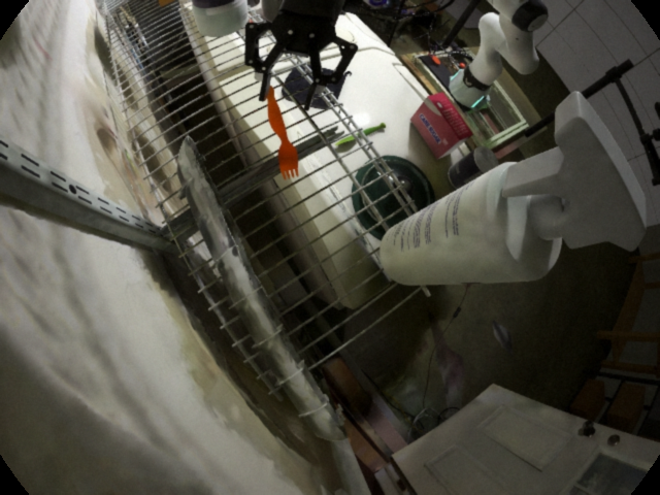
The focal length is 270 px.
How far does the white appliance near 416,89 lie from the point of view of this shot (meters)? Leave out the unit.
0.772
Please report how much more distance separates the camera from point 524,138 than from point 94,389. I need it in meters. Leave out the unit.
0.895
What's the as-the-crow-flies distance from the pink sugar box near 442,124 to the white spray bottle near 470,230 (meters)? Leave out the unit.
0.601
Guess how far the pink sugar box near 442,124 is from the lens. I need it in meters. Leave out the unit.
0.617
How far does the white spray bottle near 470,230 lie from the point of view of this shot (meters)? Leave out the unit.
0.152
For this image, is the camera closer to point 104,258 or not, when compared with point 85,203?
No
